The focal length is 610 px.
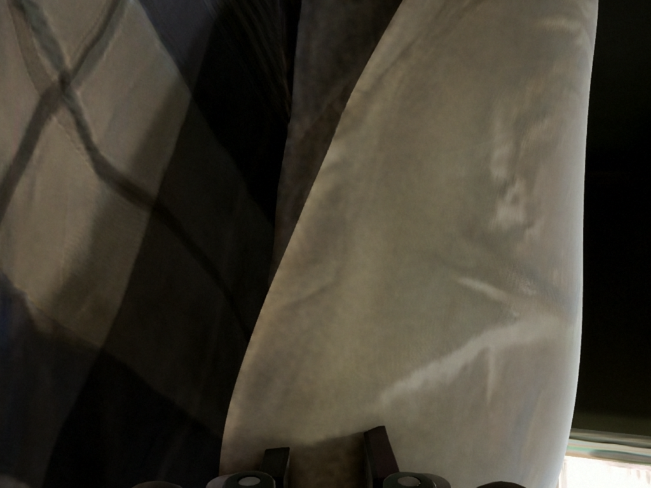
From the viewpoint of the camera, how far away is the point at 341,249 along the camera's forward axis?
0.21m

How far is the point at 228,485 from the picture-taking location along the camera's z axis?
13.5cm

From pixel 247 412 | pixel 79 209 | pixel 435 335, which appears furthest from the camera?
pixel 79 209

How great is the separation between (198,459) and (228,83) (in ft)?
0.74

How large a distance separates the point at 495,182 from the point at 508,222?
18 mm

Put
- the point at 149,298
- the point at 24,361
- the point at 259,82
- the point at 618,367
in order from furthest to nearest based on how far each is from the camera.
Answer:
1. the point at 618,367
2. the point at 259,82
3. the point at 149,298
4. the point at 24,361

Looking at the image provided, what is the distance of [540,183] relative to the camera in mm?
293

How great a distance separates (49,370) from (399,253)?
0.15 metres

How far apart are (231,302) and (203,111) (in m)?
0.12

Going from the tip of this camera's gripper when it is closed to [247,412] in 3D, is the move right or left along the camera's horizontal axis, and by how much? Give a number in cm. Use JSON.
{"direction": "left", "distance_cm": 2.2}

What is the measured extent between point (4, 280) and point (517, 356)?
19.8cm

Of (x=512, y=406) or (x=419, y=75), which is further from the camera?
(x=419, y=75)

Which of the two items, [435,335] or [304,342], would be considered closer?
[304,342]

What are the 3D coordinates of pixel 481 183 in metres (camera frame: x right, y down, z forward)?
(0.067, -0.026, 0.262)

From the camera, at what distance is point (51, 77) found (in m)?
0.24

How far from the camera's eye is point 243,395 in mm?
173

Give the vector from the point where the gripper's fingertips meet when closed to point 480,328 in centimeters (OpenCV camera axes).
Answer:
(5.7, -3.2, 4.7)

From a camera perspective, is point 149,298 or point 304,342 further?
point 149,298

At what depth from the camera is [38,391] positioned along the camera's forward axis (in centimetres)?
24.2

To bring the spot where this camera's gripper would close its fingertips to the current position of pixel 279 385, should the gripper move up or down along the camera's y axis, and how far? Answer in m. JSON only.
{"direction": "up", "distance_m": 0.023}

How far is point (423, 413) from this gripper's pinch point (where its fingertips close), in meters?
0.03

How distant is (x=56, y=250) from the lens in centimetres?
24.9

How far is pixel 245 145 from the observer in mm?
401

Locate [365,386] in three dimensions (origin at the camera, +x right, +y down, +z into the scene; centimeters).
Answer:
(1.2, 4.3, 18.5)

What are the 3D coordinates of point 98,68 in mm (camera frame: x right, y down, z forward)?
(-100, -77, 269)

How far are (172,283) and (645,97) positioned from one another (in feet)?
5.58

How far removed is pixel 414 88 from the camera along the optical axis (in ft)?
0.87
